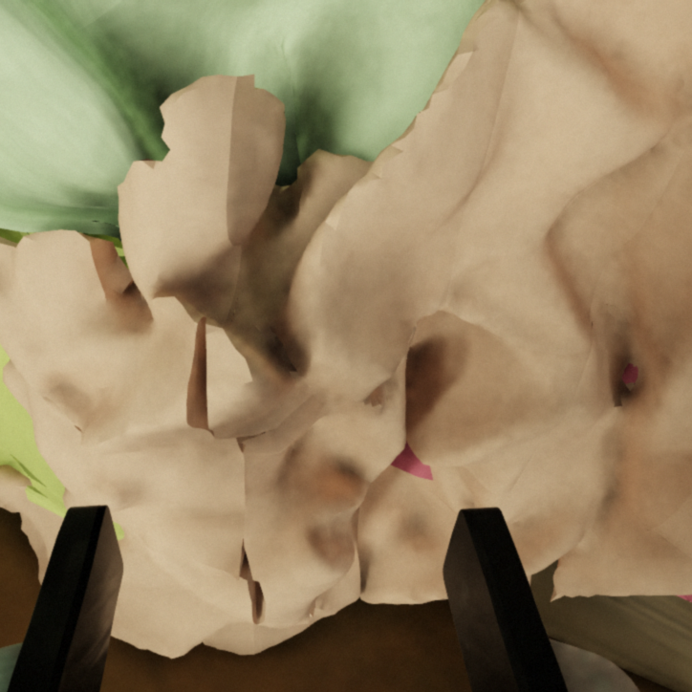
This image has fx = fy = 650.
required lateral move for the surface at (148, 481) = left
gripper advance to level with the surface at (667, 297) = 1.6 inches
lateral correction for the surface at (667, 297) = right
gripper approach distance the surface at (148, 481) = 0.8 inches
